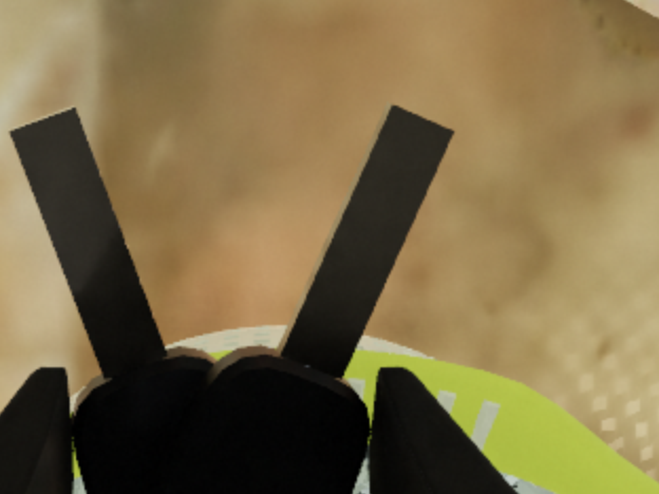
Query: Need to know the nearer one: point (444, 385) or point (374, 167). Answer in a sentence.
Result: Pretty sure it's point (374, 167).
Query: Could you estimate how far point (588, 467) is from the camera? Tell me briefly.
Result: Depth: 16.9 centimeters.
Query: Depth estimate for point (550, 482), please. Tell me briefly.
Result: Approximately 17.0 centimeters.
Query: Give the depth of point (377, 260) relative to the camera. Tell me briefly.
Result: 12.3 centimeters or so.
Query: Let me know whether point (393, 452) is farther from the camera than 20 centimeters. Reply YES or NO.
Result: NO
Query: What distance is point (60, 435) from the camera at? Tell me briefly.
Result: 11.9 centimeters or so.
